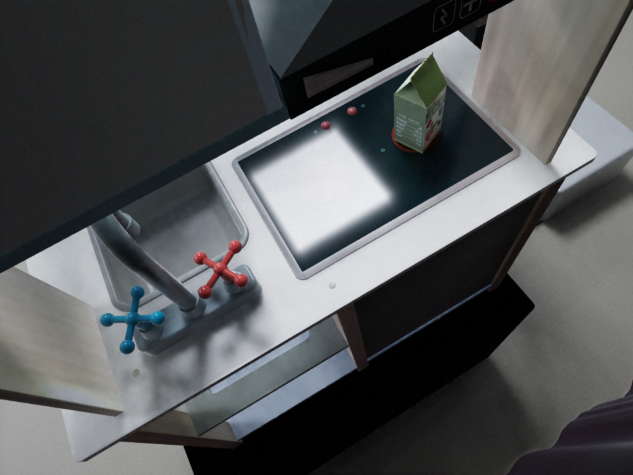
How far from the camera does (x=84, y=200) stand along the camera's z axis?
0.657 feet

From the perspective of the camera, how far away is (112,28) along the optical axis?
0.491ft

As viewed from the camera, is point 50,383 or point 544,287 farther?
point 544,287

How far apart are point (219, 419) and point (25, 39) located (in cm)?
52.5

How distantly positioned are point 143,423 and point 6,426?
45.74 inches

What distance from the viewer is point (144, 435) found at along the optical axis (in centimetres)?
45.3

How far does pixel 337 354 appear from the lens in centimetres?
75.1

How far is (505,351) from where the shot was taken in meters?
1.145

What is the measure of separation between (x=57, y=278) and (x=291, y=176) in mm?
283

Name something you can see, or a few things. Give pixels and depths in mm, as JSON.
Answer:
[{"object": "green box", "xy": [418, 130], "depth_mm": 461}, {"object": "red faucet handle", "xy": [235, 247], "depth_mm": 405}, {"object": "faucet spout", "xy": [123, 248], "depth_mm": 315}, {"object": "blue faucet handle", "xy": [128, 344], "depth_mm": 381}]

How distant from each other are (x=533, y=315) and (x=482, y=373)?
20.8 centimetres

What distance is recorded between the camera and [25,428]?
4.086 feet

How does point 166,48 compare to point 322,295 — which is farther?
point 322,295

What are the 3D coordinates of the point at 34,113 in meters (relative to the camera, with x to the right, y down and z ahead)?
(-0.100, -0.044, 0.159)

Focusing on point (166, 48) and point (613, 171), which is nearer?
point (166, 48)

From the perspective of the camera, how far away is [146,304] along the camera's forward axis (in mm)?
464

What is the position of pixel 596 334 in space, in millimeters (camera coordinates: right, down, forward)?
(709, 246, 1130)

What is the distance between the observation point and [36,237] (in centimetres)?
20.4
